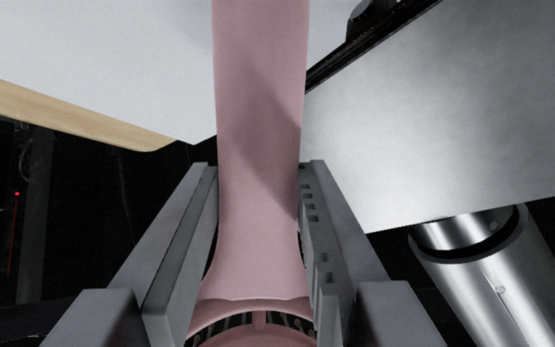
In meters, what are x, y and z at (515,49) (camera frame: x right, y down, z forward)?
(0.066, -0.034, 0.082)

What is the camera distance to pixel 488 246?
0.125m

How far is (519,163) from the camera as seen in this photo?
0.318 ft

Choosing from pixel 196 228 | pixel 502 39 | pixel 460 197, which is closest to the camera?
pixel 196 228

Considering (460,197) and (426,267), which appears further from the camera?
(426,267)

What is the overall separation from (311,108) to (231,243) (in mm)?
74

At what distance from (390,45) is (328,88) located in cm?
2.6

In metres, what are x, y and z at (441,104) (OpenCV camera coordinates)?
(0.054, -0.023, 0.098)

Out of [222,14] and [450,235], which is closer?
[222,14]

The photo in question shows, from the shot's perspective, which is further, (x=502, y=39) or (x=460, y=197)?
(x=460, y=197)

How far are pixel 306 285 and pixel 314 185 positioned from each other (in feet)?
0.080

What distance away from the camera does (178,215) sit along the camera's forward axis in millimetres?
54

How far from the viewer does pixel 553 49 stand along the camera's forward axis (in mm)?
78

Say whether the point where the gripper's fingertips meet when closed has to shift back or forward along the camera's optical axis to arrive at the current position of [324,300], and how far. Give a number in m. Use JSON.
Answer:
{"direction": "back", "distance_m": 0.041}

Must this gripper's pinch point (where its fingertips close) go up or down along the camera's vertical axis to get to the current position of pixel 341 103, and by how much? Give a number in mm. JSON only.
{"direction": "up", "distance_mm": 30}

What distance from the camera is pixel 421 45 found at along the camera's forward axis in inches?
3.61

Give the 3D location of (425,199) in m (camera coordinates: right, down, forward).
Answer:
(0.060, 0.011, 0.120)

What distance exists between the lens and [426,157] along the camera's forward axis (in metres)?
0.111

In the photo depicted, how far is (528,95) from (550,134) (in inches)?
0.56

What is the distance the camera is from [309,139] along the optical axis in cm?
13.1

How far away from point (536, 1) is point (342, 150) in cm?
7.2

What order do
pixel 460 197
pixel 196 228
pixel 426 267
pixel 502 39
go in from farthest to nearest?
pixel 426 267 > pixel 460 197 > pixel 502 39 > pixel 196 228

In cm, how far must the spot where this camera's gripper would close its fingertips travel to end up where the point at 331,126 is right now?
5.6

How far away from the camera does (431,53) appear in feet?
0.300

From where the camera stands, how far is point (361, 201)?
0.448 ft

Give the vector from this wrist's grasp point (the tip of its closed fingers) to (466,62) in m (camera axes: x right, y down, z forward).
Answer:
(0.061, -0.036, 0.010)

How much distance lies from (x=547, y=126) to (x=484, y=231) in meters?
0.048
